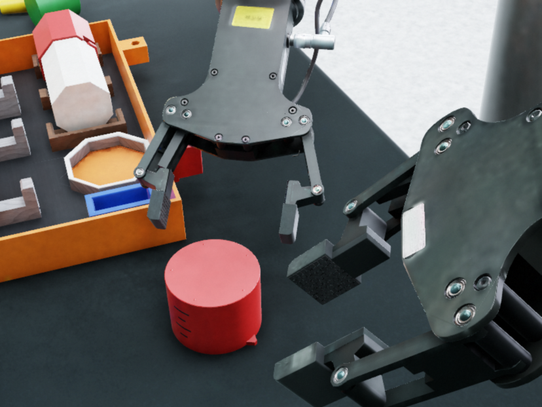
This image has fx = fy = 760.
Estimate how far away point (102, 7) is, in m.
0.800
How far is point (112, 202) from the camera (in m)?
0.532
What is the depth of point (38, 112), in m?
0.652
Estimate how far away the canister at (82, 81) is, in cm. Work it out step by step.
True size ≈ 4.6 cm
Opposite edges: (47, 90), (104, 77)
Apparent size = sqrt((104 - 47)^2 + (90 - 77)^2) = 58 px
Depth = focal length * true size / apparent size = 760 * 4.6 / 58 = 60.3 cm
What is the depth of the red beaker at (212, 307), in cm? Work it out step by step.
True size ≈ 6.9 cm
Opposite edges: (211, 239), (214, 354)
Apparent size = sqrt((214 - 211)^2 + (354 - 239)^2) = 115 px
Depth = focal length * true size / apparent size = 760 * 6.9 / 115 = 45.6 cm
